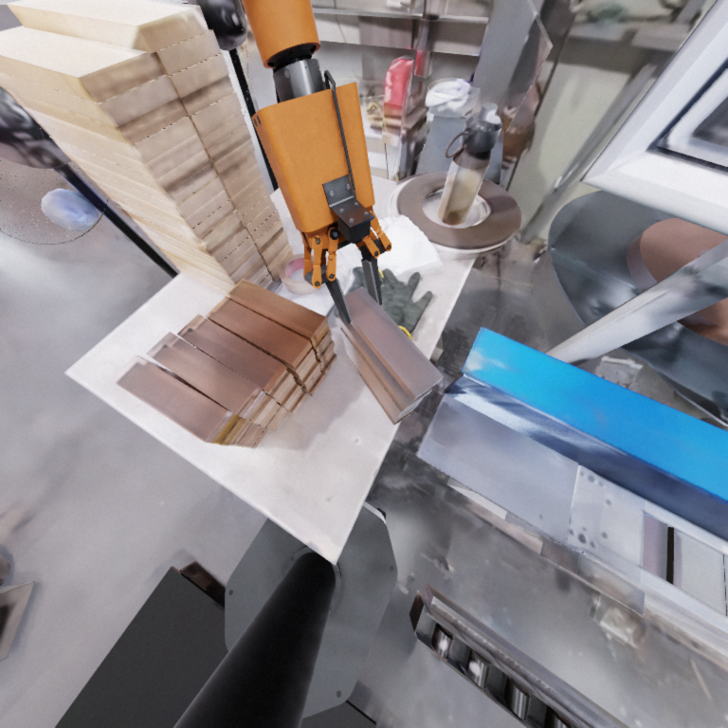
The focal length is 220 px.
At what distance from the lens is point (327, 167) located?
0.620 ft

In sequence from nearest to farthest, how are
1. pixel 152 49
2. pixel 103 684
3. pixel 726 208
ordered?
pixel 726 208 → pixel 152 49 → pixel 103 684

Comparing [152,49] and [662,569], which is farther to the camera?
[662,569]

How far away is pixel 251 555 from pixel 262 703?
21.52 inches

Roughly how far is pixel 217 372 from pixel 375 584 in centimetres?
82.3

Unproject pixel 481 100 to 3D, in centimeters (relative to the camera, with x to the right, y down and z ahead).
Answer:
(60.9, -137.2, 114.0)

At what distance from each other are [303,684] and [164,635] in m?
1.010

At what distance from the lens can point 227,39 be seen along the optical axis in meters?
1.086

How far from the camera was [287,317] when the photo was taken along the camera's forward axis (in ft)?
1.163

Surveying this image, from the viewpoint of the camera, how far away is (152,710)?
0.782 m

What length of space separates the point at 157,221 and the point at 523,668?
3.015 feet

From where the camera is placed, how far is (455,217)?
646 millimetres

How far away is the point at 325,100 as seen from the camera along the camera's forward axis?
16.6cm

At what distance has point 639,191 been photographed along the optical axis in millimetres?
252

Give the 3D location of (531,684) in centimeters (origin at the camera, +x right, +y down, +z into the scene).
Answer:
(22.1, 42.3, 28.9)

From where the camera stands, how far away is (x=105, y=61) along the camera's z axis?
239 mm

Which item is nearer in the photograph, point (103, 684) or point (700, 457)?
point (700, 457)
